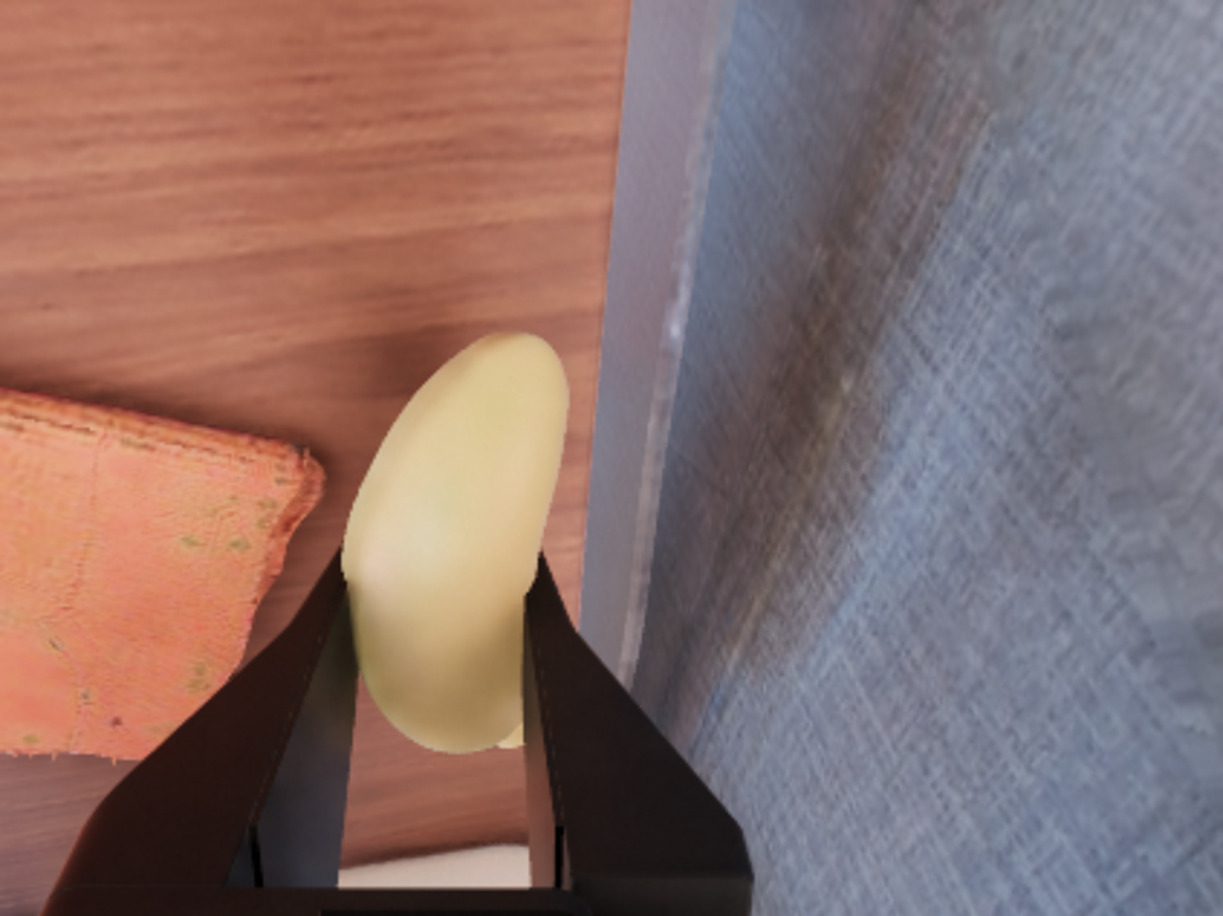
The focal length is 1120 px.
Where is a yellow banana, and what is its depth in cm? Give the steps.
Location: (435, 521)
Opposite edges: (347, 523), (540, 550)
Size in the image = sqrt((540 - 347)^2 + (550 - 523)^2) = 195 px
Real size: about 3.1 cm
Depth = focal length * real size / size in the image = 1120 * 3.1 / 195 = 17.8 cm
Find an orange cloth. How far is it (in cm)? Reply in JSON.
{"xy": [114, 611], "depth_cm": 23.1}
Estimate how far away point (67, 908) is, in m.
0.119
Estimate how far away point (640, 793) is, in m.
0.136
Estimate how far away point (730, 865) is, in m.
0.125
